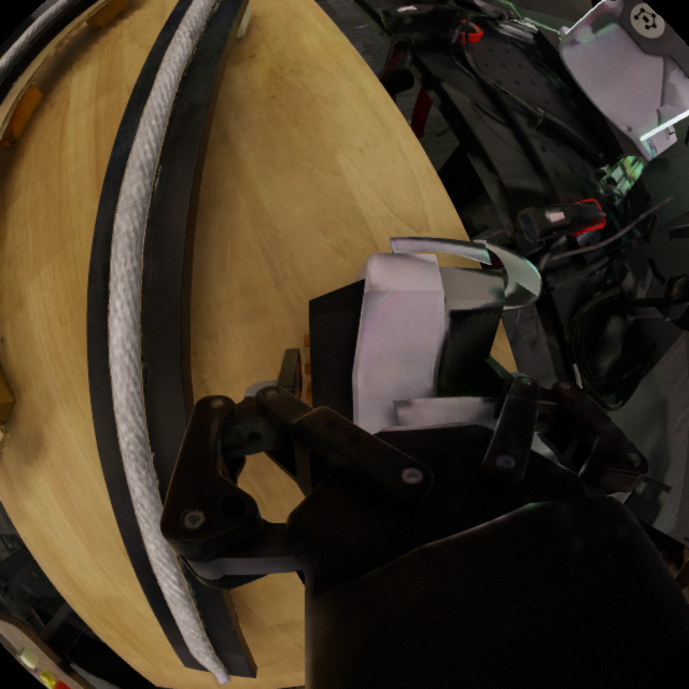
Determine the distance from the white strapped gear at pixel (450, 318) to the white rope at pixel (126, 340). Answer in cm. 15.8 centimetres.
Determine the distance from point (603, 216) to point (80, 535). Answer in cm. 56.4 centimetres.
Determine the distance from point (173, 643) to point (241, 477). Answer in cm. 18.0 centimetres.
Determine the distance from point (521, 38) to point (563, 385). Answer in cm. 39.6 centimetres.
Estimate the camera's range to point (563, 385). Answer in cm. 10.6 centimetres.
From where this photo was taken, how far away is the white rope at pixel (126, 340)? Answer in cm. 13.3 centimetres.
